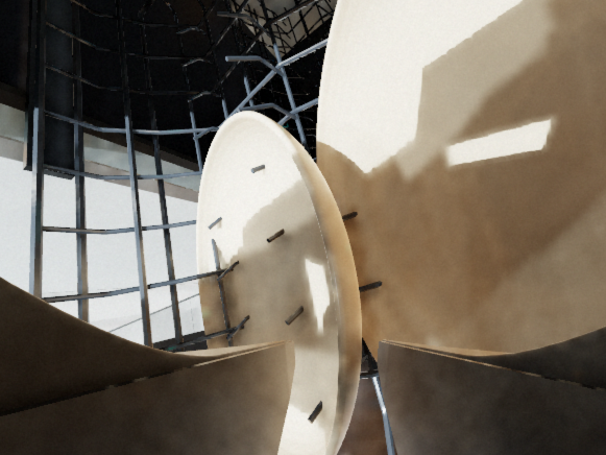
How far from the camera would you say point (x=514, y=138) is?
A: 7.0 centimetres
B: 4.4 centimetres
A
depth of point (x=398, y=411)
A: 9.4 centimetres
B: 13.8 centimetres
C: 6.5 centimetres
C
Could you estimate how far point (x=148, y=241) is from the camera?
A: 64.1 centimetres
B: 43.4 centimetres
B
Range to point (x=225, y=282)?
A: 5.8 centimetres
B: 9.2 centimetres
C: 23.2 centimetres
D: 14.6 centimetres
C
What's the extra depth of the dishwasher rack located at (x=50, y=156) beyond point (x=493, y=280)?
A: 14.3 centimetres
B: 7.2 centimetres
A
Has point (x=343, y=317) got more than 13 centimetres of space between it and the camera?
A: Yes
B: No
B
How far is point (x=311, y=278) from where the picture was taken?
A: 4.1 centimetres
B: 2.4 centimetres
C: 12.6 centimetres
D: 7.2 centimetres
C
